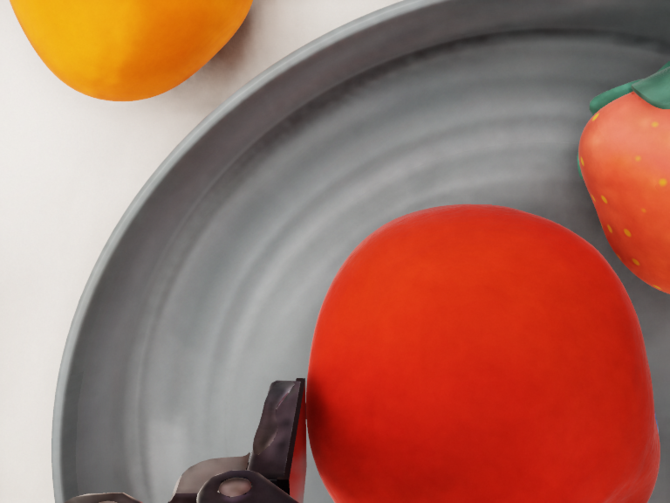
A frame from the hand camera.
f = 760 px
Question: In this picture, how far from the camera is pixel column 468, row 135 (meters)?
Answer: Roughly 0.195 m.

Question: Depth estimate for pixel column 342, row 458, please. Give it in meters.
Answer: Estimated at 0.148 m.

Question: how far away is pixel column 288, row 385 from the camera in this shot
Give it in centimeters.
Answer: 15.0 cm.

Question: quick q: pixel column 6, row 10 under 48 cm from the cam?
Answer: Yes.

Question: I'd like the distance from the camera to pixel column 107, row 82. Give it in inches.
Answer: It's 6.5 in away.

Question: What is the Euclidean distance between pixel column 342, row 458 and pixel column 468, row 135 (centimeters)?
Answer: It's about 9.1 cm.

